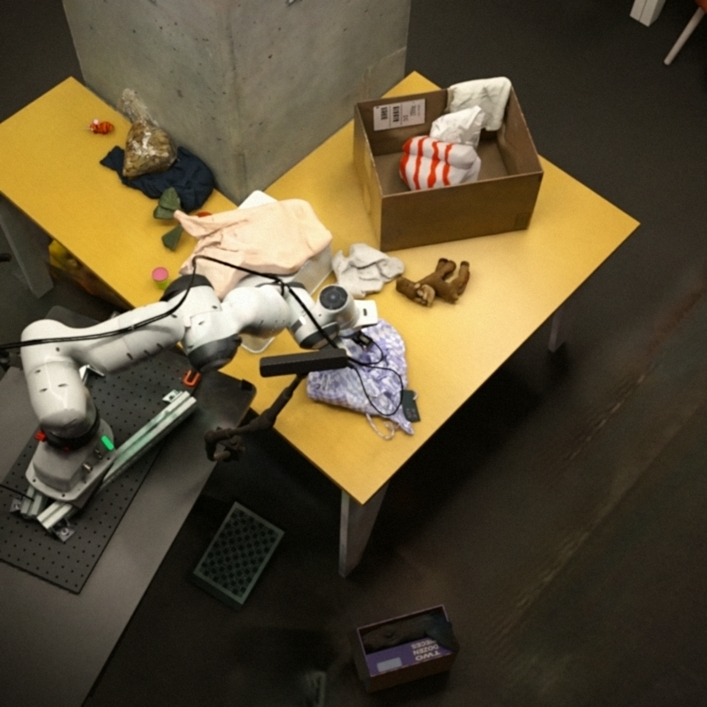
- How far does the red plush seen at 170,202 sit from point 127,273?
- about 0.8 feet
- Depth estimate for the purple box seen at 413,633, please.
- about 9.9 feet
- What distance separates the light pink cloth seen at 287,233 from the camera?
- about 9.2 feet
- Tell me the distance from the viewpoint to point 152,300.
- about 9.6 feet
